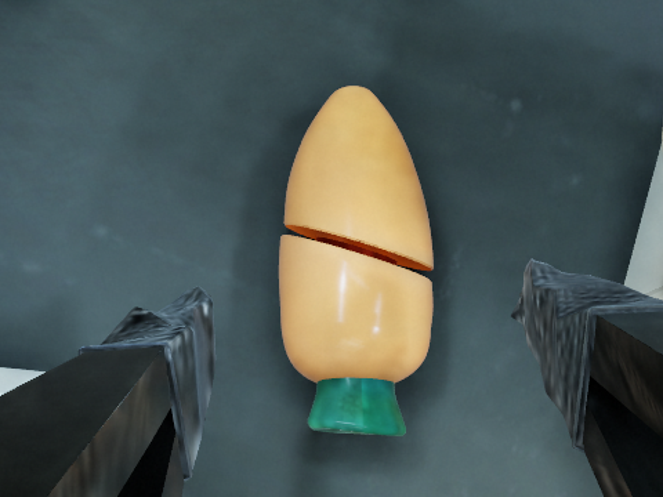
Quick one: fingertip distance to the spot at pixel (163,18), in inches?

about 5 in

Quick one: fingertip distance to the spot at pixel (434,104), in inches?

about 4 in

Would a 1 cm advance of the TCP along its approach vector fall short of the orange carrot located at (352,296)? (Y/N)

Y

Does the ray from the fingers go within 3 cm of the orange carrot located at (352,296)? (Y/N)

Y

